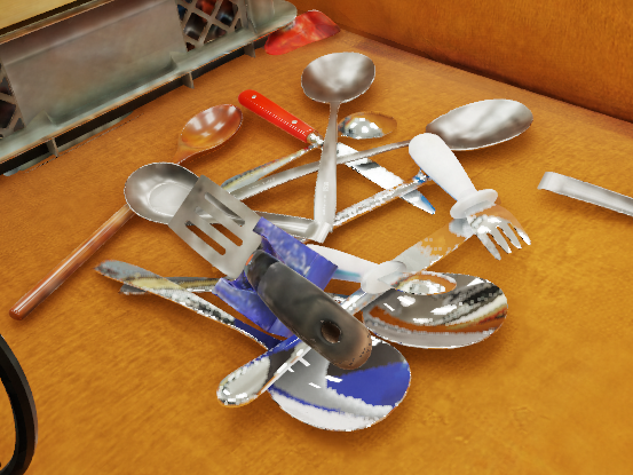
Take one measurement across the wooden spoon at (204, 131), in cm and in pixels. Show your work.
True span ≈ 5.8 cm
Edges: (177, 146), (242, 113)
Span in pixels = √((242 − 177)² + (146 − 113)²) = 73 px
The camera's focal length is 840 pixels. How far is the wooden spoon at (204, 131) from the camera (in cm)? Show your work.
Distance from the camera = focal length × true span ÷ span in pixels = 840 × 5.8 ÷ 73 = 66.7 cm
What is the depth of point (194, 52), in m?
0.731
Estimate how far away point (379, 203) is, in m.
0.556
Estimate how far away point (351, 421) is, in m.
0.403
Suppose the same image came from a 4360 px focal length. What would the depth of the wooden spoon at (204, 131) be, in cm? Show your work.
Distance from the camera = focal length × true span ÷ span in pixels = 4360 × 5.8 ÷ 73 = 346.4 cm
